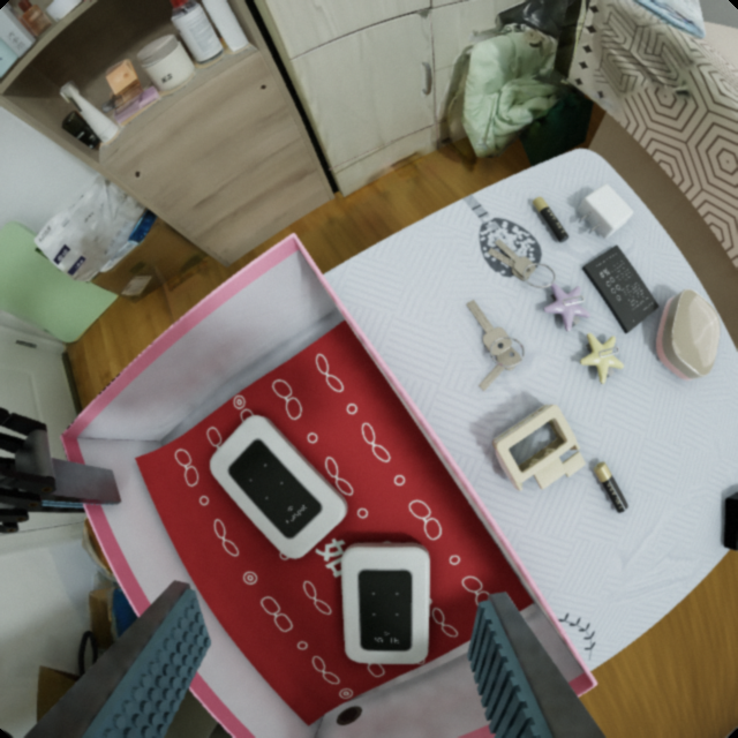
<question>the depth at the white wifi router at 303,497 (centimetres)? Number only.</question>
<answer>21</answer>
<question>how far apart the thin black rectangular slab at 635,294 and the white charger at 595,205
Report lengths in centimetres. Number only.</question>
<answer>8</answer>
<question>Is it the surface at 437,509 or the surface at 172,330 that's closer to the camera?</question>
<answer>surface at 172,330</answer>
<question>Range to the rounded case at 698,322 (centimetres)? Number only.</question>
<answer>20</answer>
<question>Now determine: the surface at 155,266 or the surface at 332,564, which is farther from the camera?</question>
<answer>surface at 155,266</answer>
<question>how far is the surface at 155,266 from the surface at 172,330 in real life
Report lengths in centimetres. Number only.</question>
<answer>111</answer>
